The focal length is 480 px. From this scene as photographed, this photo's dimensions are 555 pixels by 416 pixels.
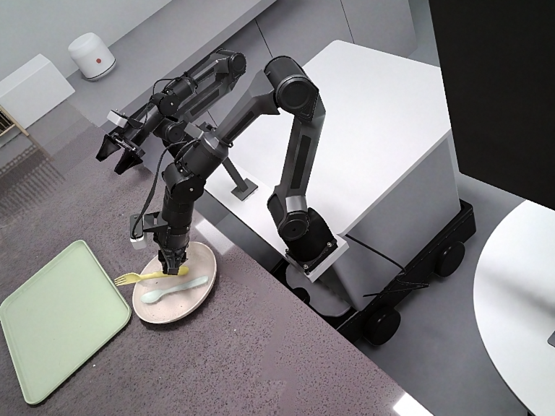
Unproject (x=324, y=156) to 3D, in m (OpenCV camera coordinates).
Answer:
(0.123, -0.136, 1.256)

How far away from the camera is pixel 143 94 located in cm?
172.6

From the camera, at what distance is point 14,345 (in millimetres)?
1084

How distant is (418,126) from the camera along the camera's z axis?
119.0 cm

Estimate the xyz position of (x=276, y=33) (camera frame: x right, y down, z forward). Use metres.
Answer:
(-0.005, -0.766, 2.086)

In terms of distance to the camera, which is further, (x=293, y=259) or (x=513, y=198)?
(x=513, y=198)

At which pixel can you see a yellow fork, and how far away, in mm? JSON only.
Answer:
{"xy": [135, 278], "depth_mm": 1016}

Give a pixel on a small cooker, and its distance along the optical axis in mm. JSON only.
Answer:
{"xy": [84, 58], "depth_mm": 1895}

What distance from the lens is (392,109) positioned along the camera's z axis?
4.159ft

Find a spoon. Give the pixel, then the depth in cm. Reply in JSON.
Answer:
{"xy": [200, 280], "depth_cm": 97.0}

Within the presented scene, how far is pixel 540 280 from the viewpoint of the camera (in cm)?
86.0

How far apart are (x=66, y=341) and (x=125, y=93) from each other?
3.430 feet

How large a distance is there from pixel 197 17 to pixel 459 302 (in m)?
1.521

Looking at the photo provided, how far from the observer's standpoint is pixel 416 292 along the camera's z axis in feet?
5.510

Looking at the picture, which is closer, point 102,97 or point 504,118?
point 504,118

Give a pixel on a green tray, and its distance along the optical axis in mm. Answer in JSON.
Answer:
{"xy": [76, 320], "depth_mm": 1059}

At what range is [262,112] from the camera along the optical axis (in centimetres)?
77.9

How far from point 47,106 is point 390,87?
4.603ft

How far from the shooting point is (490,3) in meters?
0.466

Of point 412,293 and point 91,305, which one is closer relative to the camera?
point 91,305

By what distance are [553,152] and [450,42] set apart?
6.74 inches
